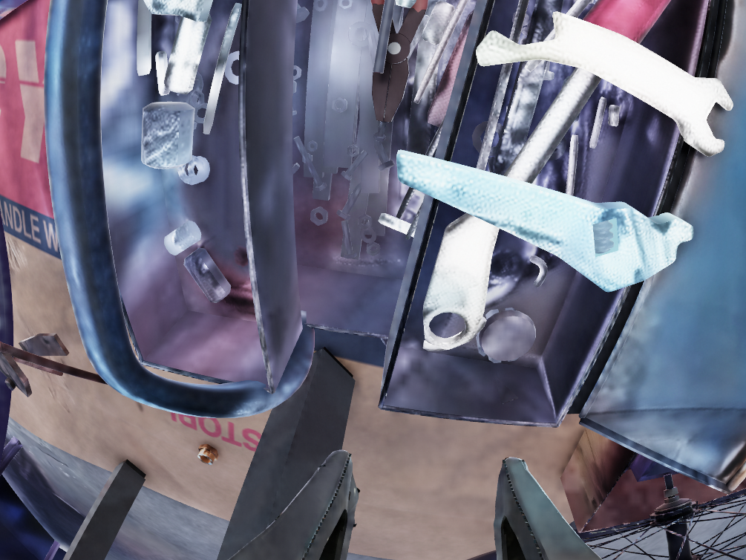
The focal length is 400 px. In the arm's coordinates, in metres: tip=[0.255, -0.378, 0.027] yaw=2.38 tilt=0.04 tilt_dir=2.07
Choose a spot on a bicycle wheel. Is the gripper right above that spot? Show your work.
Bicycle wheel: at (672, 512)
Where the gripper would land: (424, 309)
Gap right in the image ~ 0.264 m
Gap up in the image ~ -0.264 m
Image right, in the arm's axes = (cos(yaw), sin(yaw)) = (cos(2.38), sin(2.38)) = (-0.724, 0.690)
Image up, in the arm's axes = (-sin(yaw), cos(yaw)) = (-0.690, -0.724)
Move = gap right * image right + gap up * image up = 0.264 * (-0.724, 0.690) + (-0.264) * (-0.690, -0.724) = (-0.009, 0.373) m
Goal = tip + move = (0.255, -0.378) + (-0.009, 0.373) = (0.246, -0.005) m
Length of the move = sqrt((-0.009)**2 + 0.373**2) = 0.373 m
Lined up (within 0.02 m)? 0.373 >= 0.02, so no
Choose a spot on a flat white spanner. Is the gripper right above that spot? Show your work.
Flat white spanner: at (623, 62)
Where the gripper would land: (424, 309)
Gap right in the image ~ 0.068 m
Gap up in the image ~ 0.103 m
Image right, in the arm's axes = (cos(yaw), sin(yaw)) = (cos(2.38), sin(2.38)) = (-0.724, 0.690)
Image up, in the arm's axes = (-sin(yaw), cos(yaw)) = (-0.690, -0.724)
Move = gap right * image right + gap up * image up = 0.068 * (-0.724, 0.690) + 0.103 * (-0.690, -0.724) = (-0.120, -0.028) m
Goal = tip + move = (0.255, -0.378) + (-0.120, -0.028) = (0.135, -0.406) m
Length of the move = sqrt((-0.120)**2 + (-0.028)**2) = 0.123 m
Lined up (within 0.02 m)? 0.123 >= 0.02, so no
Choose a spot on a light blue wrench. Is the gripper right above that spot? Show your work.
Light blue wrench: at (616, 246)
Where the gripper would land: (424, 309)
Gap right in the image ~ 0.075 m
Gap up in the image ~ 0.033 m
Image right, in the arm's axes = (cos(yaw), sin(yaw)) = (cos(2.38), sin(2.38)) = (-0.724, 0.690)
Image up, in the arm's axes = (-sin(yaw), cos(yaw)) = (-0.690, -0.724)
Move = gap right * image right + gap up * image up = 0.075 * (-0.724, 0.690) + 0.033 * (-0.690, -0.724) = (-0.077, 0.028) m
Goal = tip + move = (0.255, -0.378) + (-0.077, 0.028) = (0.178, -0.350) m
Length of the move = sqrt((-0.077)**2 + 0.028**2) = 0.082 m
Lined up (within 0.02 m)? 0.082 >= 0.02, so no
